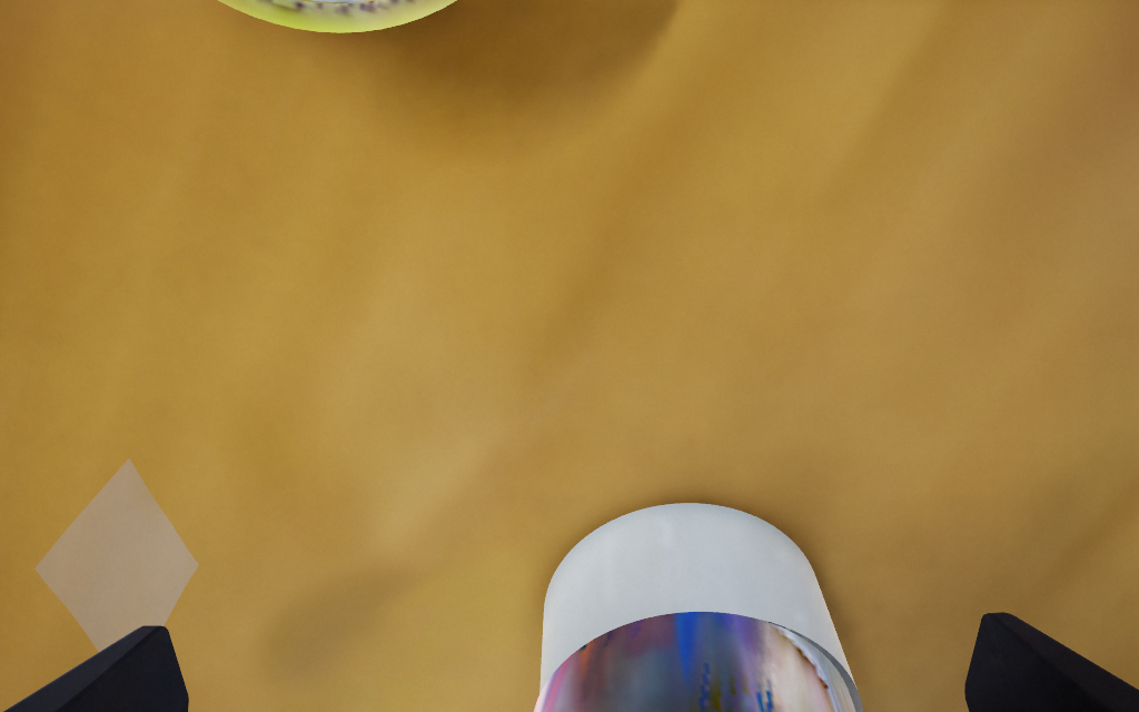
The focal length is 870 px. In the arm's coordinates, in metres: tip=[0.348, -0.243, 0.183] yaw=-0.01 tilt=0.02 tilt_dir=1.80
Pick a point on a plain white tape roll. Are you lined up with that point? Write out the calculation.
Plain white tape roll: pixel (602, 582)
Spot straight below the gripper: (575, 285)
Offset right in the image ≈ 0.007 m
Offset up in the image ≈ -0.075 m
Image right, in the arm's axes = (cos(yaw), sin(yaw)) = (cos(-0.01), sin(-0.01)) = (1.000, -0.010)
Image up, in the arm's axes = (-sin(yaw), cos(yaw)) = (0.010, 1.000)
Move = offset right × image right + offset up × image up = 0.007 × (1.000, -0.010) + (-0.075) × (0.010, 1.000) = (0.006, -0.075) m
Target = tip + move = (0.348, -0.243) + (0.006, -0.075) = (0.354, -0.318) m
Distance to move = √(0.006² + (-0.075)²) = 0.075 m
Lined up (within 0.02 m)? 0.075 ≥ 0.02, so no
